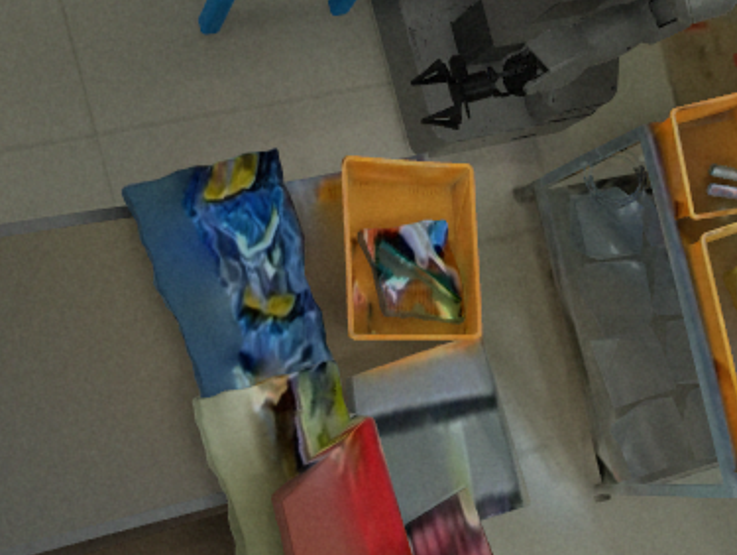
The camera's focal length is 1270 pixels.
Input: What depth does the camera see the blue packs at 248,300 at? Use centimeters. A rough figure will do. Answer in a sentence.
Output: The blue packs at 248,300 appear at a camera distance of 250 centimeters.
Input: In three-dimensional space, how far apart are the pale packs at 248,463 and the blue packs at 248,300? Use centimeters. A rough figure will do. Answer in a sentence.
Output: The pale packs at 248,463 and the blue packs at 248,300 are 32 centimeters apart.
Input: Find the distance between the surface at 523,489 and the camera. Use centimeters. A rough figure will do. Answer in a sentence.
Output: Judging by eye, the surface at 523,489 is 260 centimeters from the camera.
Input: Can you tell me which is farther away, the surface at 447,489 or the surface at 478,58? Answer in a sentence.
Output: Comparing how far the surface at 447,489 and the surface at 478,58 are from the camera, the farther is the surface at 478,58.
Input: How far is the surface at 594,54 from me, looking through this camera? Use centimeters. A rough figure will do. Answer in a sentence.
Output: The surface at 594,54 sits 268 centimeters from the camera.
Input: Can you tell how far the pale packs at 248,463 is from the camera? Use centimeters. A rough figure will do. Answer in a sentence.
Output: From where the picture was taken, the pale packs at 248,463 are about 242 centimeters away.
Input: How far off is the surface at 620,52 from whoever took this picture? Use centimeters. A rough figure will do. Answer in a sentence.
Output: The surface at 620,52 has a depth from the camera of 271 centimeters.
